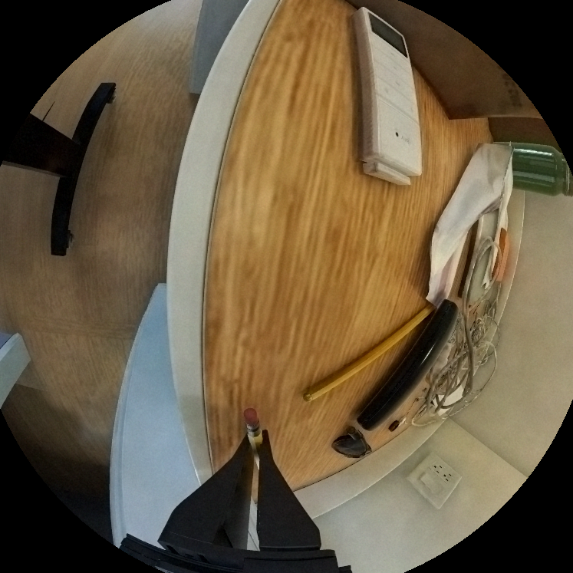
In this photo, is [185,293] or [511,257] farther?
[511,257]

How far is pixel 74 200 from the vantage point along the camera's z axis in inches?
18.02

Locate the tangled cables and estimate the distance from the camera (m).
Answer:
(470, 347), 0.176 m

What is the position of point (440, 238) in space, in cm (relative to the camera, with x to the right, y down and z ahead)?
(12.5, -3.9, 13.8)

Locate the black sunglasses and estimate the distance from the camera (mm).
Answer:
[345,445], 191 mm

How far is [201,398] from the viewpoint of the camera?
110 millimetres

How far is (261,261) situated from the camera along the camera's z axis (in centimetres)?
9.2

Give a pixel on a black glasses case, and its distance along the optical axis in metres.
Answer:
[406, 386], 0.160 metres

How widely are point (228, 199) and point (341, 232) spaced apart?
59mm

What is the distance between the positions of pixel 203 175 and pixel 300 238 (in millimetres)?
51

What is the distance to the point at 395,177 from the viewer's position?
3.76 inches

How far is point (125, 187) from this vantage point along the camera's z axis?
549mm

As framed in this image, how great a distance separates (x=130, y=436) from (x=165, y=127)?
886mm

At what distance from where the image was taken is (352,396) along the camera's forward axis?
0.169 meters

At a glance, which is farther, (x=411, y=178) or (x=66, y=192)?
(x=66, y=192)

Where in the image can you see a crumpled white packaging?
[483,182]

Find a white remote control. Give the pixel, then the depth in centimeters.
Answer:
(383, 100), 7.1 centimeters

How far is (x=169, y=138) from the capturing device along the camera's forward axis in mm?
558

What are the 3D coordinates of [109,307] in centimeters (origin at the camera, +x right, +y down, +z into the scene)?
(-70.9, 8.2, 64.3)

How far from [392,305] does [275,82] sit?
0.521 feet

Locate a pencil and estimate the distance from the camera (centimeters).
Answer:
(250, 419), 8.1 centimeters

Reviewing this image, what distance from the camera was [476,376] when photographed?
0.368 m
